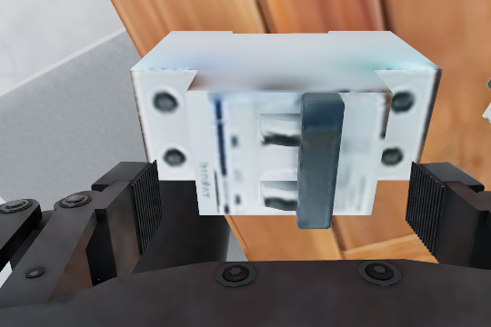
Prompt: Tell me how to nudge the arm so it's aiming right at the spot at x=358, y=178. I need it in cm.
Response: Right by 2.1 cm, up by 0.1 cm

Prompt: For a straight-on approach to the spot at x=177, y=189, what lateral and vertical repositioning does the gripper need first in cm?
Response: Left by 11.5 cm, down by 14.2 cm

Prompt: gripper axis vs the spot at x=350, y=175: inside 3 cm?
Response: Yes

